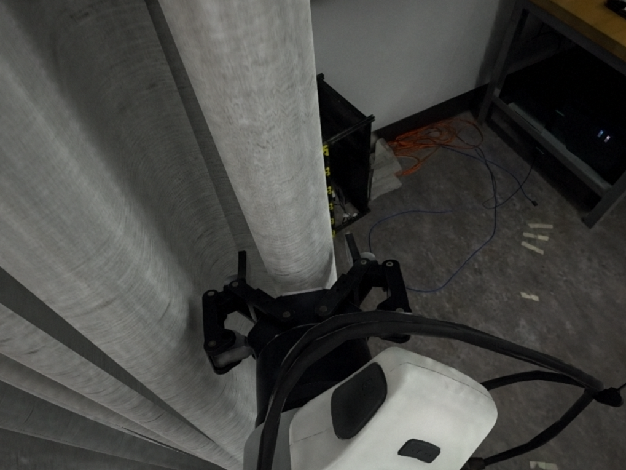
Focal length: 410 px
the spot at pixel <381, 30> depth value - 172.0 centimeters
depth to the spot at pixel <306, 245> - 29.4 centimeters
the spot at pixel <119, 183> to the spot at pixel <222, 111> depth separation - 4.2 centimeters
the spot at pixel <296, 55> range from camera - 18.1 centimeters
